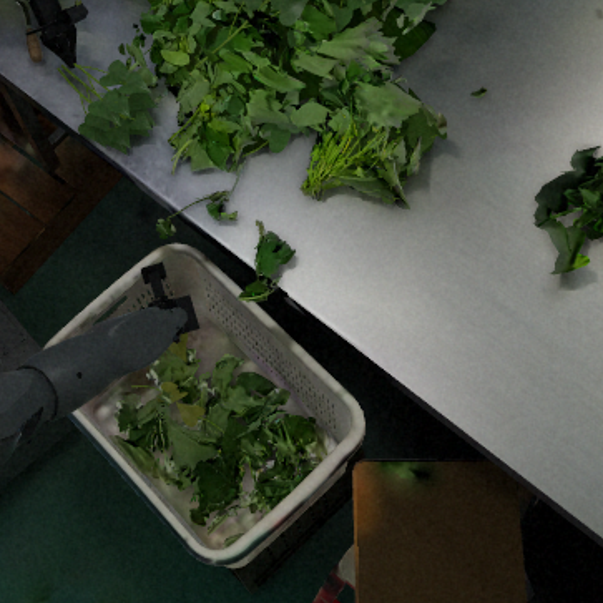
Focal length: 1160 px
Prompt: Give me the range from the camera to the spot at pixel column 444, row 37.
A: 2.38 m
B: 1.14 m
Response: A

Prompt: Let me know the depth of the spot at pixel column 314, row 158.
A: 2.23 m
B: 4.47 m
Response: A

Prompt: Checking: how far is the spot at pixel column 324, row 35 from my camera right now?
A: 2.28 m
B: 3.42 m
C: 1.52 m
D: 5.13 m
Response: A

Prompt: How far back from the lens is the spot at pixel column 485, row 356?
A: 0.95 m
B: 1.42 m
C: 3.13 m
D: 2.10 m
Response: D

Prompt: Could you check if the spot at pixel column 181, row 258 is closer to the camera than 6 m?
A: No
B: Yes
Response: B

